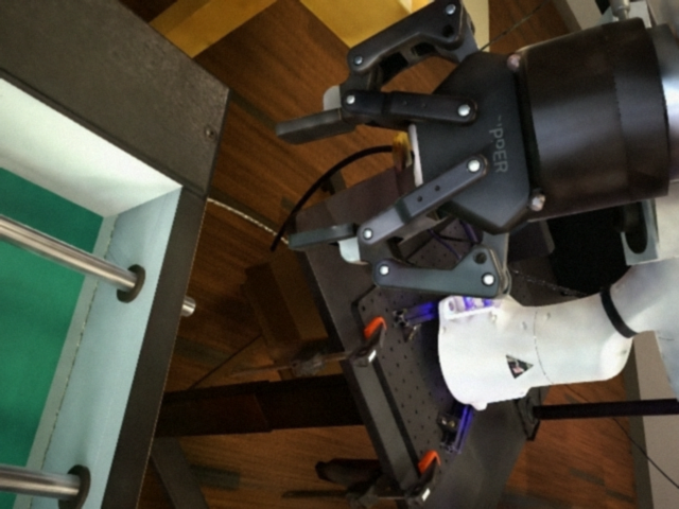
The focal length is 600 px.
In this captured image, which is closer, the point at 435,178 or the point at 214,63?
the point at 435,178

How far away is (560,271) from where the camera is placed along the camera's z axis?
4.929ft

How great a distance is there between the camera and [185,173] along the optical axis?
0.477 m

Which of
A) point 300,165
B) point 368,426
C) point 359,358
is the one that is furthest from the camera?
point 300,165

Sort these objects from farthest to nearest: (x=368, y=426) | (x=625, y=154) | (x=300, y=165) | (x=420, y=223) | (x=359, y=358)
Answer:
1. (x=300, y=165)
2. (x=368, y=426)
3. (x=359, y=358)
4. (x=420, y=223)
5. (x=625, y=154)

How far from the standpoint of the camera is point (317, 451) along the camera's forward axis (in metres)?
1.779

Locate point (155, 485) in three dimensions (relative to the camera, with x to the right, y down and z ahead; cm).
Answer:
(-41.4, 51.9, 134.5)

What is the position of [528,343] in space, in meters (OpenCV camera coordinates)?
(0.257, 0.120, 0.812)

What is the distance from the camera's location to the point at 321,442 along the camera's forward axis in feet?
5.908

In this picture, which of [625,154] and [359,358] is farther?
[359,358]

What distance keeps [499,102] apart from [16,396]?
40.5 cm

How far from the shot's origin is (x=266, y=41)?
6.506 ft

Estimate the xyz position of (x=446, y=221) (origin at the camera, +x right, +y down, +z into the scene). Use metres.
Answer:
(0.197, -0.062, 1.104)

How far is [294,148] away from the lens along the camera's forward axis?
198.3 cm

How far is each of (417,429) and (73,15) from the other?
676 millimetres

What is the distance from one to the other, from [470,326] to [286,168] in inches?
46.72

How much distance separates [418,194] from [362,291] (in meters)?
0.586

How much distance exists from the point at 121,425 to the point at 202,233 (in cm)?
123.5

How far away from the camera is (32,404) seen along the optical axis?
0.459 m

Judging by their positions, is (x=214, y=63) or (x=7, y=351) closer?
(x=7, y=351)

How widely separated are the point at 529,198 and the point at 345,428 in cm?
174.3

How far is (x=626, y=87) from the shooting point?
0.217m

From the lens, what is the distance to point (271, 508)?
1.594 m
